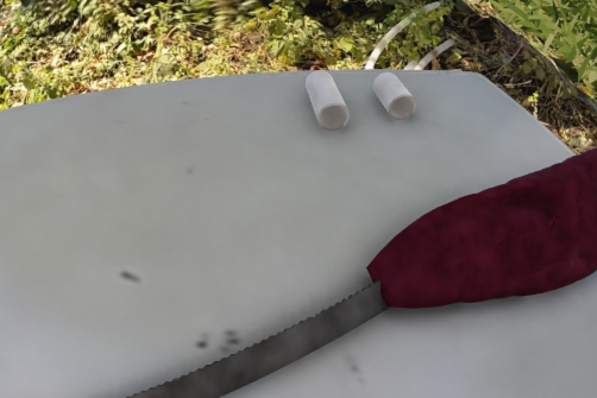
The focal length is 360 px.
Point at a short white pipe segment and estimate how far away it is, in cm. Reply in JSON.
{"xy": [327, 115], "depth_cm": 22.5}
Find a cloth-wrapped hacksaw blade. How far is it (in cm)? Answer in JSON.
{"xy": [536, 237], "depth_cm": 13.1}
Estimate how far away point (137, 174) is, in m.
0.174
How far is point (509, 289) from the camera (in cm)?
12.5
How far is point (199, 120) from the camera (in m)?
0.216
